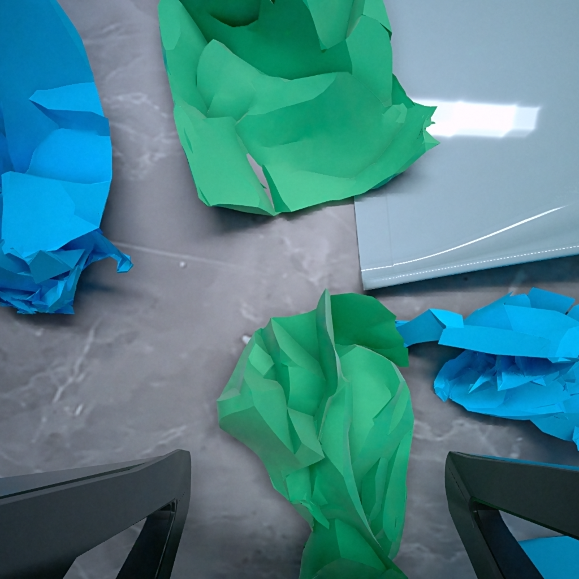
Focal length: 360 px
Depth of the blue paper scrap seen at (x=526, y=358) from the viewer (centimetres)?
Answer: 10.1 cm
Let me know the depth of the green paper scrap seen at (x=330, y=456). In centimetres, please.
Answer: 10.0 cm
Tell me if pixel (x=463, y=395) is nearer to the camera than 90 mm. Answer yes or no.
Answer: no
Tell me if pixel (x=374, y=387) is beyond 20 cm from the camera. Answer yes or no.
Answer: no
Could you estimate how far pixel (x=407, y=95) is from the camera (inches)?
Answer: 4.6 in
